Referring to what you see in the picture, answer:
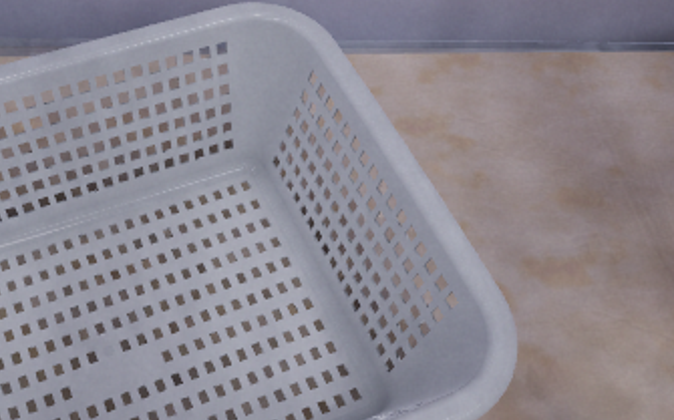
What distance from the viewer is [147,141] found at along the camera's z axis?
439mm

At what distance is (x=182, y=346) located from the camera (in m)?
0.413

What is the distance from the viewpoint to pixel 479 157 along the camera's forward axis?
1.752ft

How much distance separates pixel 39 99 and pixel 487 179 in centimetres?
30.5

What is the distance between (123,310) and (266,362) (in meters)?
0.093

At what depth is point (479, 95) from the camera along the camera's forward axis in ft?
1.865

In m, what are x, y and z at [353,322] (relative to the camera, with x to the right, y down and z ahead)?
(0.008, 0.069, 0.427)

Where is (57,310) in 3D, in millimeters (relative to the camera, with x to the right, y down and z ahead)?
(-171, 61, 408)

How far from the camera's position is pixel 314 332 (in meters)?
0.430

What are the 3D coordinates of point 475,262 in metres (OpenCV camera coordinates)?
(0.064, 0.027, 0.350)

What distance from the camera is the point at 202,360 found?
40.6 cm

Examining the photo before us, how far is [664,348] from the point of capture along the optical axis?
0.469 m

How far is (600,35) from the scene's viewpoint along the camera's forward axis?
62.6 centimetres

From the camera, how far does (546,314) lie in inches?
18.47
